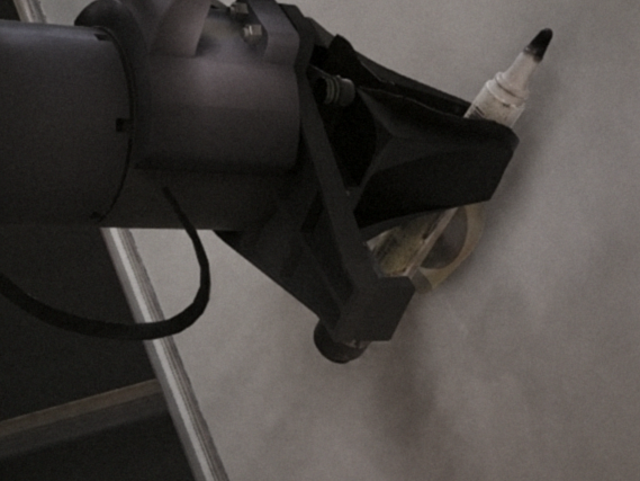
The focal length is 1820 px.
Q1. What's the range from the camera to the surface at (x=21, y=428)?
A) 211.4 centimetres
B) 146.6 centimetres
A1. B

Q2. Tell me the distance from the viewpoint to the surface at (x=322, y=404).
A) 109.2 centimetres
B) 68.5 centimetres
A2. B

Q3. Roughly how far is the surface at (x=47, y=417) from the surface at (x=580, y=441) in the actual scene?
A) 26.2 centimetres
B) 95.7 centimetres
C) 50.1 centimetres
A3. B

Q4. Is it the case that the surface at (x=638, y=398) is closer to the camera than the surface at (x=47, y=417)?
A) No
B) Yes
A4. B

